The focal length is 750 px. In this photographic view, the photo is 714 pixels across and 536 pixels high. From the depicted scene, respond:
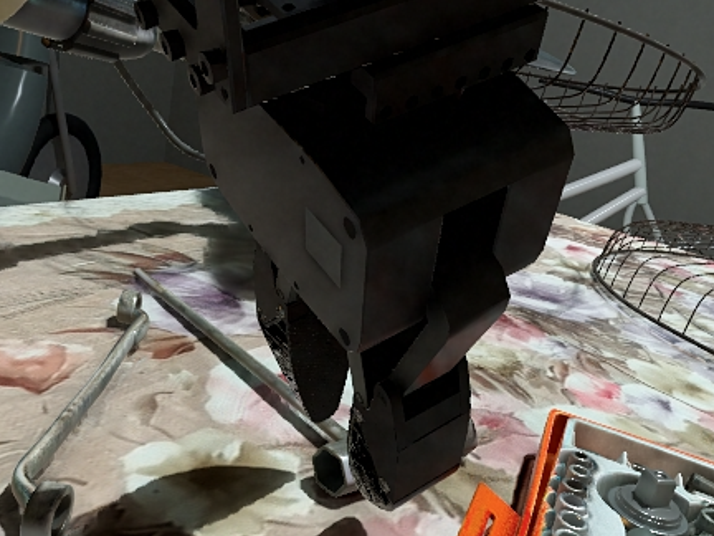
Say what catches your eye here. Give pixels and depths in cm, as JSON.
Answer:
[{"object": "offset ring spanner", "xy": [47, 498], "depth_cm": 23.3}]

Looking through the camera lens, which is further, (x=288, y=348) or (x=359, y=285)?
(x=288, y=348)

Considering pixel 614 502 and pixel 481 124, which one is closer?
pixel 481 124

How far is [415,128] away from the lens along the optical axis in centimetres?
15.4

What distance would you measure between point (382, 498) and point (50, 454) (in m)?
0.128

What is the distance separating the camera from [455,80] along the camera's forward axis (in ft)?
0.487

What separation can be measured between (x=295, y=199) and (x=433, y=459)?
0.104m

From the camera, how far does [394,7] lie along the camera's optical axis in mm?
130

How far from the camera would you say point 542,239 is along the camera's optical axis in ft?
0.591

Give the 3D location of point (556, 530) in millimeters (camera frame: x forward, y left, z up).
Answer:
(259, -67, -89)

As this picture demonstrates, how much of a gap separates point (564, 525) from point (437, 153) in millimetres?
168

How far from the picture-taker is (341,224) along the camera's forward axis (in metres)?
0.147

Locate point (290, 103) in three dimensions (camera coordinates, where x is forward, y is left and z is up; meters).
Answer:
(0.157, 0.014, 0.035)

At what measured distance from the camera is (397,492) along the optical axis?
0.228 meters

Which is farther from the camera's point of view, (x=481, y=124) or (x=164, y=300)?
(x=164, y=300)

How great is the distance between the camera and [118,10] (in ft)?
1.281

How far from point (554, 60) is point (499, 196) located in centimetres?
68.9

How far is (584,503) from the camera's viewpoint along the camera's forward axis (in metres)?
0.279
